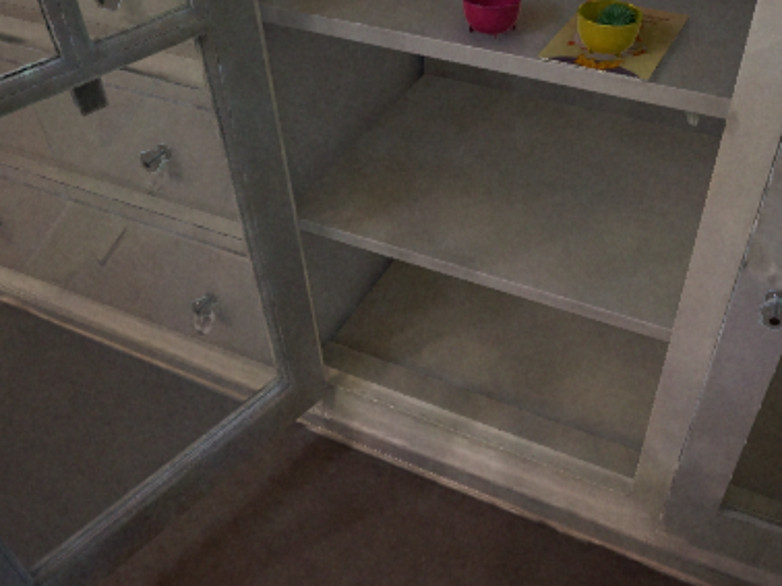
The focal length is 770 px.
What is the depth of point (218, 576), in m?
1.036
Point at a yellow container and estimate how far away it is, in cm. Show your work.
Location: (605, 42)
Edge pixels: (577, 28), (639, 28)
Apparent size = 639 - 577 = 62 px
True size ≈ 5.4 cm
Distance = focal length · true size / apparent size = 770 · 5.4 / 62 = 67.1 cm
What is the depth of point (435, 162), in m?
1.080
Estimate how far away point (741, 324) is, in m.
0.728
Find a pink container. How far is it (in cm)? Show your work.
Location: (485, 1)
Edge pixels: (463, 11), (519, 11)
Apparent size = 519 - 463 = 56 px
True size ≈ 5.2 cm
Distance = focal length · true size / apparent size = 770 · 5.2 / 56 = 71.5 cm
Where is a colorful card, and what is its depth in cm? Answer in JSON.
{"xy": [650, 44], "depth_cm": 72.0}
